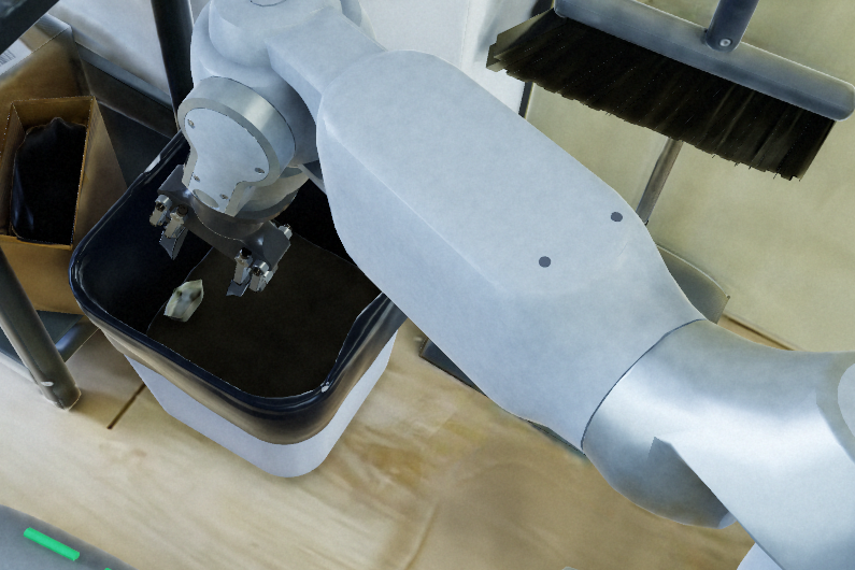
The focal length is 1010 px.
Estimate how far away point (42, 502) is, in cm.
97.7
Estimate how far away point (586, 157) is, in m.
1.02
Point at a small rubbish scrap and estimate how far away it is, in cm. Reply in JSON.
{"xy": [183, 296], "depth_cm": 91.0}
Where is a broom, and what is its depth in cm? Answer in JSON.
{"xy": [592, 66], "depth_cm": 74.1}
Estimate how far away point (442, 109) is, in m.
0.41
